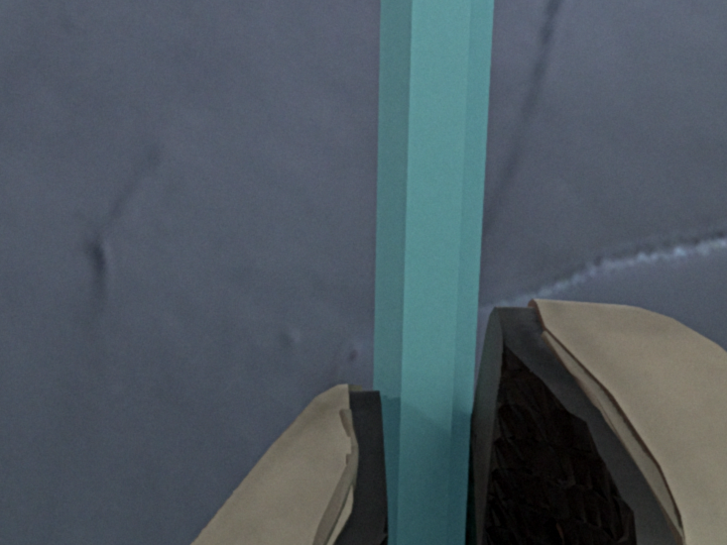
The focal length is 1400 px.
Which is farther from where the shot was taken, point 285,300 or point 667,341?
point 285,300

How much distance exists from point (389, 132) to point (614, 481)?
36mm

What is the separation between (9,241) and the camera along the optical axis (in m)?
0.207

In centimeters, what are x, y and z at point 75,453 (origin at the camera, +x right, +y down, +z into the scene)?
(-4.3, 2.7, 20.9)

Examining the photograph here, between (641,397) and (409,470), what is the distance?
0.036m

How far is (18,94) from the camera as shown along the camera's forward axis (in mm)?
203

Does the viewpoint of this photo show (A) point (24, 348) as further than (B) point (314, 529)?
Yes

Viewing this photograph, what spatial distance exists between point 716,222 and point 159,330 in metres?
0.080

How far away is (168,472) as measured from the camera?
0.205 meters

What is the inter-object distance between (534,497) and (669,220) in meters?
0.101

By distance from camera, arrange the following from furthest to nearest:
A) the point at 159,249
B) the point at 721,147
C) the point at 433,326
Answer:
the point at 159,249
the point at 721,147
the point at 433,326

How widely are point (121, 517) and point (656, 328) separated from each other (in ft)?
0.460

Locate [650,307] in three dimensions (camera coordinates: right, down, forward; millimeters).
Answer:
(37, 5, 182)

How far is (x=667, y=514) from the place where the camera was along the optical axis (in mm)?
72

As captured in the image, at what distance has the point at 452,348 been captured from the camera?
0.106 m

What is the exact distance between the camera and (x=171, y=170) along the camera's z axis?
0.198 metres

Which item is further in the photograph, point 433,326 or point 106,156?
point 106,156

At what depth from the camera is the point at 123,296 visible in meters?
0.203

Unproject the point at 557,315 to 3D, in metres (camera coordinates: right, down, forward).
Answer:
(0.012, 0.003, 0.084)

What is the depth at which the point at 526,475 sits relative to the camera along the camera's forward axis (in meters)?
0.085

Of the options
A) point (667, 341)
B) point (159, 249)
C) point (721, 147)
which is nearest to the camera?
point (667, 341)

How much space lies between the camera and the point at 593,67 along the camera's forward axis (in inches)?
7.09
